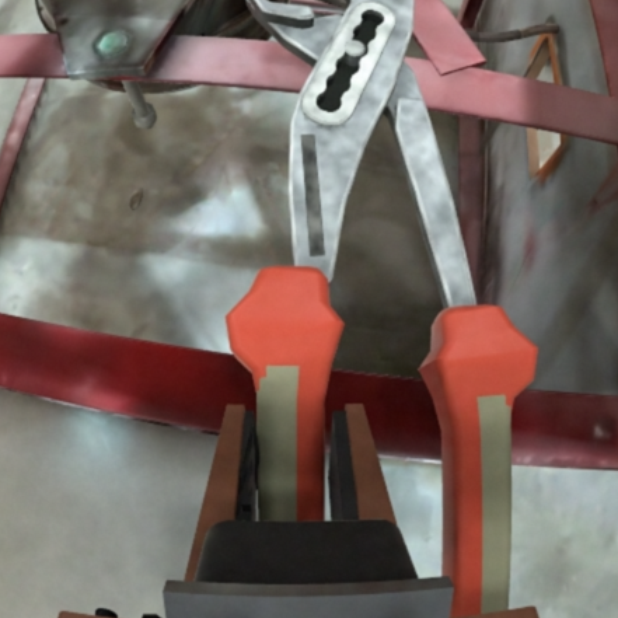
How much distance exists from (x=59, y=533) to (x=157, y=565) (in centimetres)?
11.3

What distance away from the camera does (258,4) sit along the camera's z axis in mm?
178

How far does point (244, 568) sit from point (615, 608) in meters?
0.680

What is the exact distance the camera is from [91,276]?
1.948 feet

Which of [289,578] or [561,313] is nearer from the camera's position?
[289,578]

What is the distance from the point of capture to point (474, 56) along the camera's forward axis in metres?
0.248

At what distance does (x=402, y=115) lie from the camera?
170 mm

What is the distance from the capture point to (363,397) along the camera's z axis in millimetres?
211

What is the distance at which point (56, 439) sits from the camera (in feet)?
1.814

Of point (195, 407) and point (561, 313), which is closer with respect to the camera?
point (195, 407)

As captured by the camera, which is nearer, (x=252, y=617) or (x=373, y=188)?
(x=252, y=617)

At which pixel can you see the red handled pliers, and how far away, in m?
(289, 380), 0.140 m

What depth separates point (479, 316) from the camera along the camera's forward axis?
14.9 centimetres

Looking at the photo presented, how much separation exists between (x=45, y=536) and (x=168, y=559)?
0.140 meters

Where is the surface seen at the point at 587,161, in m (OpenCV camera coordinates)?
(0.192, -0.097, 0.341)

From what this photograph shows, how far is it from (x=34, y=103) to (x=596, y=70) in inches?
25.41

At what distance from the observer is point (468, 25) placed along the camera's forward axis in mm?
663

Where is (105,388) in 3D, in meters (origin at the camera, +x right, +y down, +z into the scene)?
(-0.080, 0.032, 0.209)
